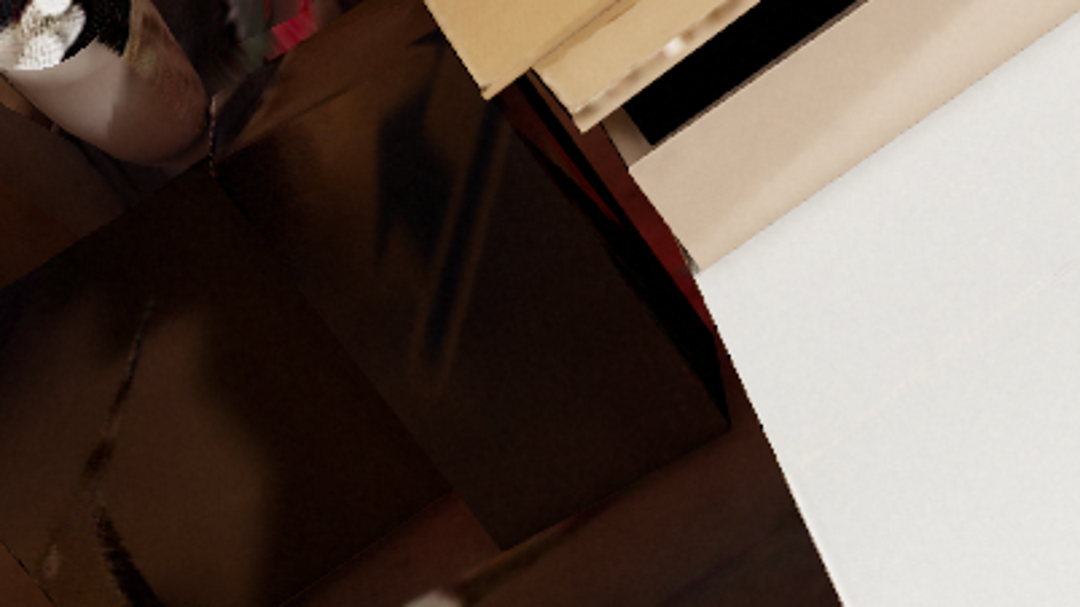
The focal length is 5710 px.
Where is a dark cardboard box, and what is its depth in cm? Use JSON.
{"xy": [444, 221], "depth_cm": 418.0}
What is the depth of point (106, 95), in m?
3.95
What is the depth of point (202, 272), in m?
4.31
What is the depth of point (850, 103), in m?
3.07
